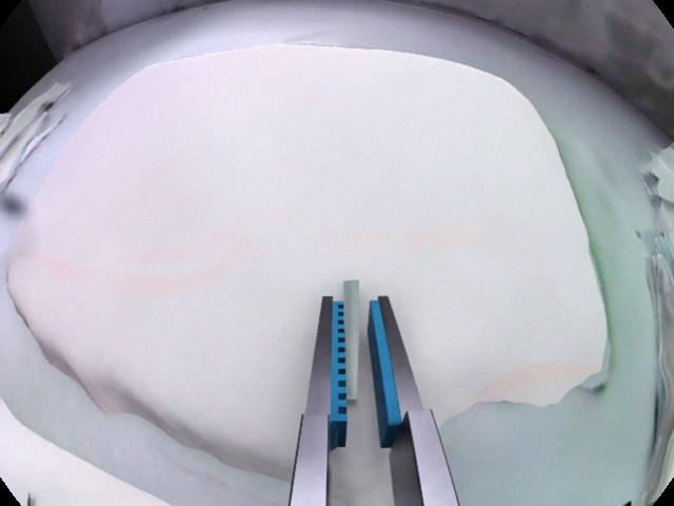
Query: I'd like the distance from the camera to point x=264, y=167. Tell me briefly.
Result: Around 14.7 centimetres.
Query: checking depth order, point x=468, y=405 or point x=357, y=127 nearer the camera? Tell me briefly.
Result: Point x=468, y=405 is closer to the camera.
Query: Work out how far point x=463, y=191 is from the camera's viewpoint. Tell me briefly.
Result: 14.5 centimetres, roughly.
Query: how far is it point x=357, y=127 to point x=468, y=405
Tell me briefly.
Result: Roughly 16.8 centimetres.
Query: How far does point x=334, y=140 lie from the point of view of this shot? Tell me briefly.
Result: Close to 15.7 centimetres.
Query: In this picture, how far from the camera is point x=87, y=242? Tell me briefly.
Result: Somewhere near 12.4 centimetres.
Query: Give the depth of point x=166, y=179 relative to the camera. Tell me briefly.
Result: 14.4 centimetres, roughly.
